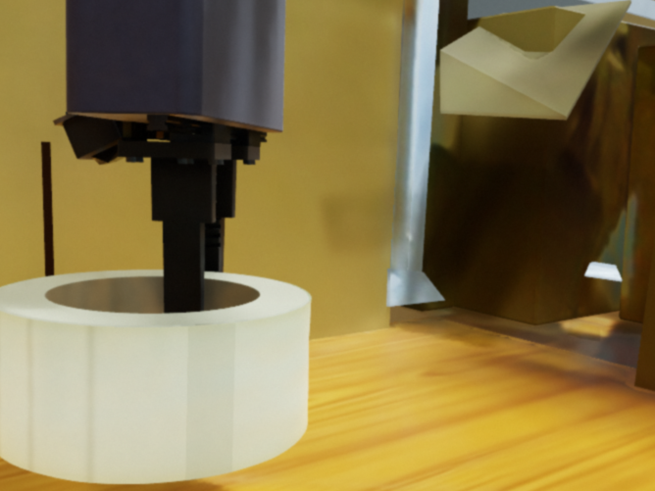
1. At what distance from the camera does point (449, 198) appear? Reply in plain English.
The depth is 729 millimetres.
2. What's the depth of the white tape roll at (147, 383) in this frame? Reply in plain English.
227 millimetres from the camera.
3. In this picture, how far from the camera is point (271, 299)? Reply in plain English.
Depth: 275 millimetres.
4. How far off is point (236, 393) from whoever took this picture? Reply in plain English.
That's 239 millimetres.
